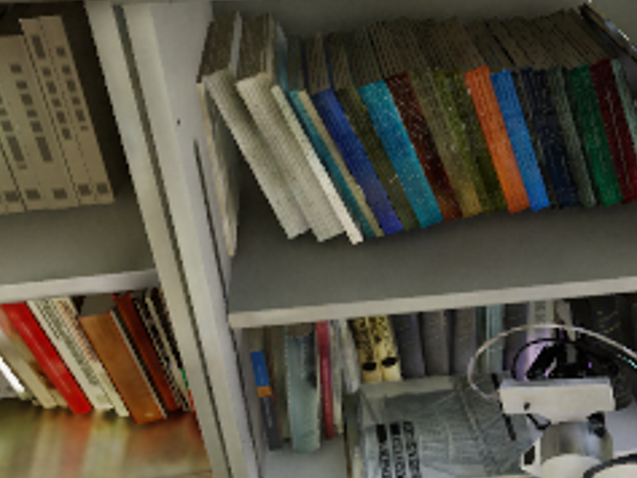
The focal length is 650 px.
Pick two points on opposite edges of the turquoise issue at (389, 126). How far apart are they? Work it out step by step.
Real size ≈ 26.7 cm
Endpoints: (351, 32), (429, 225)
Size in the image = √((429 - 351)² + (225 - 32)²) = 208 px
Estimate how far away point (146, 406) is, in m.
0.946
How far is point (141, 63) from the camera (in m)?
0.511
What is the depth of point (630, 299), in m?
0.905
